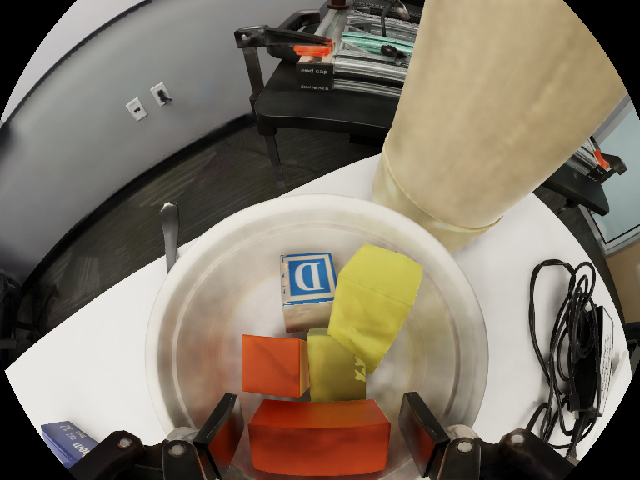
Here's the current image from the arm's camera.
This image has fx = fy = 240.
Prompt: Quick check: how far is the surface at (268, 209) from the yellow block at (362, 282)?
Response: about 5.1 cm

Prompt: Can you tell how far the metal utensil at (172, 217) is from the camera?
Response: about 17.4 cm

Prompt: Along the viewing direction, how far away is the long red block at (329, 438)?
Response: about 7.2 cm

